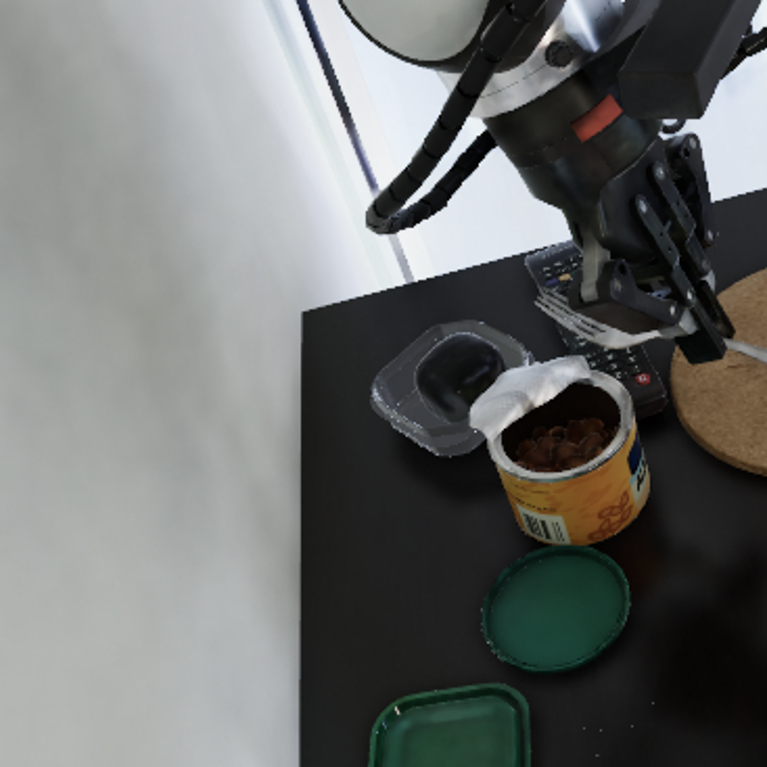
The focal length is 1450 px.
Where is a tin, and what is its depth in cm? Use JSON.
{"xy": [508, 412], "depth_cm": 83.1}
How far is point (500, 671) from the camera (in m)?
0.809
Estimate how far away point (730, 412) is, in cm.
86.6
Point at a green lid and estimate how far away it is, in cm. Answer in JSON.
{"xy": [561, 600], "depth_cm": 82.4}
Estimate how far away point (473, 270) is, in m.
1.026
